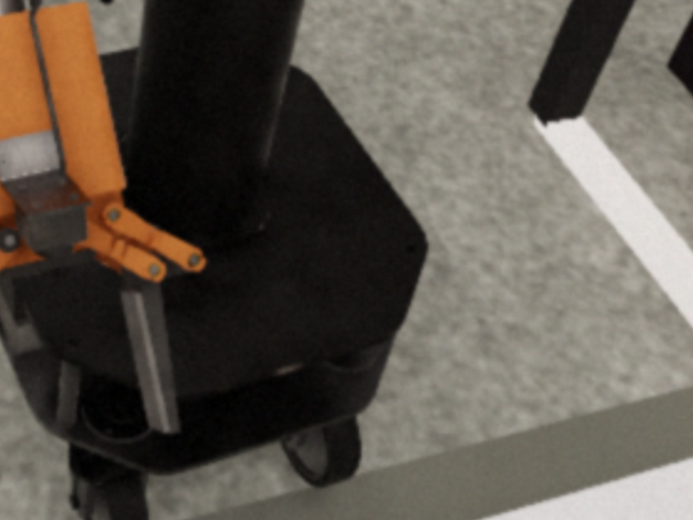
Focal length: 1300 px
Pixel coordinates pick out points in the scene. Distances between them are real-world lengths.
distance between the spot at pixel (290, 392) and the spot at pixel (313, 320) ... 0.14 metres
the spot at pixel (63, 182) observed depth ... 0.51 metres
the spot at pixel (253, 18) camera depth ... 1.21 metres
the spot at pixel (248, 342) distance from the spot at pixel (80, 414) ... 0.22 metres
